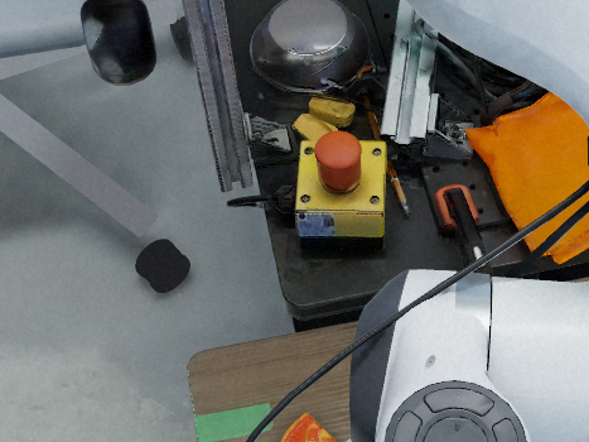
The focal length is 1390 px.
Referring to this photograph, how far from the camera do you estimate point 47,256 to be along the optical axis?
6.681 ft

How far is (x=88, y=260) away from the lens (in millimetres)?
2028

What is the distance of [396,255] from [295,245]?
0.086 metres

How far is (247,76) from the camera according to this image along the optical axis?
4.217ft

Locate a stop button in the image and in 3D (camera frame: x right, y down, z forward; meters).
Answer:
[326, 220], at (0.026, -0.001, 1.142)

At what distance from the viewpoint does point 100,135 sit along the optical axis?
7.038ft

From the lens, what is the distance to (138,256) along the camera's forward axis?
196.2 cm

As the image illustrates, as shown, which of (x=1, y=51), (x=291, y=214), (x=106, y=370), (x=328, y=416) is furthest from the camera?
(x=106, y=370)

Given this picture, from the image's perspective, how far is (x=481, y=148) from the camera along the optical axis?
1183 millimetres

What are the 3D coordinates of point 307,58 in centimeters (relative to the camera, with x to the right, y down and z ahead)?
(1.2, -14.5, 125.0)

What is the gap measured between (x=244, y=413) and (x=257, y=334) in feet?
2.736

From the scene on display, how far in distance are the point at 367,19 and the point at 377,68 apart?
0.221 feet

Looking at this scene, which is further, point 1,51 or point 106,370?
point 106,370

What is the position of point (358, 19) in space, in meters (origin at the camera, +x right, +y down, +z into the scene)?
(0.060, -0.189, 1.308)

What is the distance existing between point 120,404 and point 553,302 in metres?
1.250

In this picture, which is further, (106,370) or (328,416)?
(106,370)

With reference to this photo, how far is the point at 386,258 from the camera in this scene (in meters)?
1.172

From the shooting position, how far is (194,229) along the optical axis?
6.707 feet
